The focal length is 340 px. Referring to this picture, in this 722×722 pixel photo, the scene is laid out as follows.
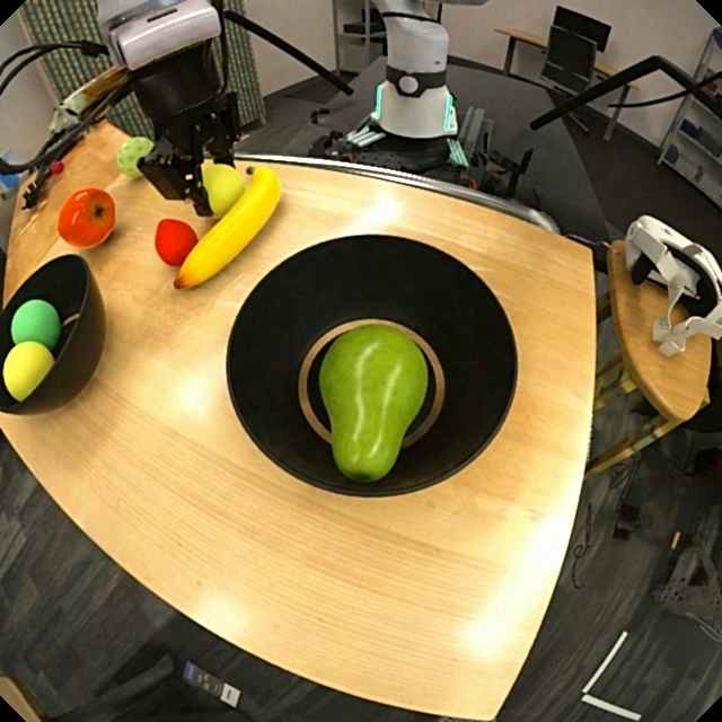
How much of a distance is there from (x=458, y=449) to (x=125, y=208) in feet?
1.650

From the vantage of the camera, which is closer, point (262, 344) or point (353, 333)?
point (353, 333)

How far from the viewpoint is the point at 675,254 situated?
1.050 feet

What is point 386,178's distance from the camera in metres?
0.394

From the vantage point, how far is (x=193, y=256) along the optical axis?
268 mm

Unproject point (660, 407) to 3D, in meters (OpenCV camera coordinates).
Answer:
(0.384, 0.060, 0.312)

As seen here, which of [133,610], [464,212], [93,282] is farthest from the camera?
[133,610]

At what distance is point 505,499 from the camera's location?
0.203 metres

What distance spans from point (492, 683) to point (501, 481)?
5.96 inches

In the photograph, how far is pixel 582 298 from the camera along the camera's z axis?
10.85 inches

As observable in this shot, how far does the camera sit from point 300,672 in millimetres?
153

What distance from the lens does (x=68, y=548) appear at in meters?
0.875

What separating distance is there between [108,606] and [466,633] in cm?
142.6

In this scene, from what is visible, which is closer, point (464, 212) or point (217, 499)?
point (217, 499)

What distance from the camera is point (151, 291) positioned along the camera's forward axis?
0.951 ft

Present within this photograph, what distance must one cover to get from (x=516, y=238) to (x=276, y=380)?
0.270 metres

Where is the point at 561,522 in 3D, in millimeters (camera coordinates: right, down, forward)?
(142, 115, 192)

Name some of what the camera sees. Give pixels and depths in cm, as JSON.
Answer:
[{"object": "red fruit", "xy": [81, 209], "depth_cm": 27.0}, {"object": "goggles", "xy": [660, 263], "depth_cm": 28.9}, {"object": "black bowl", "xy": [261, 399], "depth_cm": 20.6}, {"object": "yellow banana", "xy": [205, 261], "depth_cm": 27.0}, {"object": "green ball", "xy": [32, 322], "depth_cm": 22.0}, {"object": "green fruit", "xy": [380, 389], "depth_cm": 16.8}]
